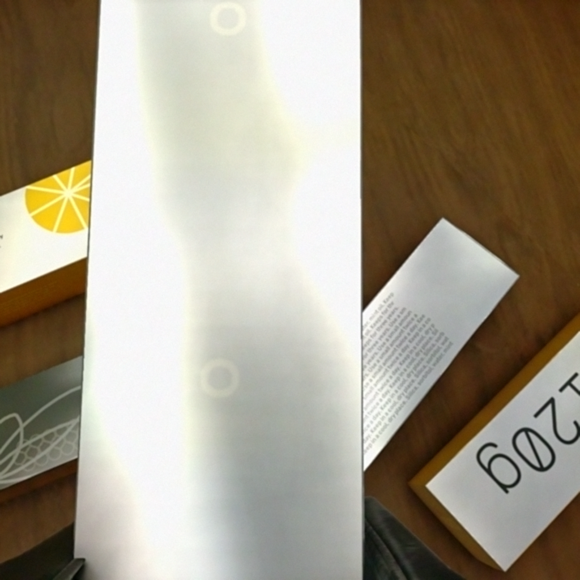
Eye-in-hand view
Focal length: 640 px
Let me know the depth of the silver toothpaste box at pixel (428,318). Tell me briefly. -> The depth is 27.6 cm.
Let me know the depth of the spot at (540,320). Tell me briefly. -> The depth is 31.5 cm.
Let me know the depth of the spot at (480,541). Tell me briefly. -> The depth is 24.9 cm.
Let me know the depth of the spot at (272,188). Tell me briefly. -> The depth is 8.4 cm.
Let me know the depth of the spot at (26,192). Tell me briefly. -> The depth is 28.7 cm.
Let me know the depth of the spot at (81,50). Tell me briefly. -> The depth is 35.2 cm.
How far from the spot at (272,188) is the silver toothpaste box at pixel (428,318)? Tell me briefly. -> The distance is about 20.3 cm.
